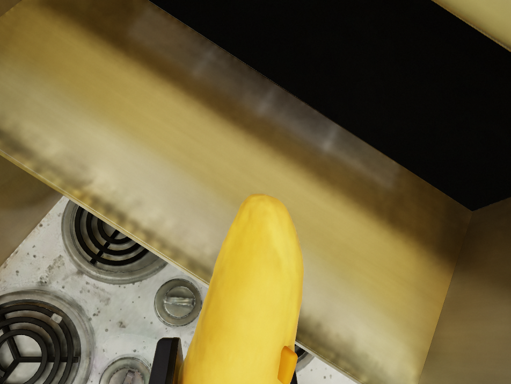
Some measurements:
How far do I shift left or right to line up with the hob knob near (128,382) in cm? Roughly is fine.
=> left by 10
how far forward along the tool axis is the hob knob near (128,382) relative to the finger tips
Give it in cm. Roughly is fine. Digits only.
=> 14
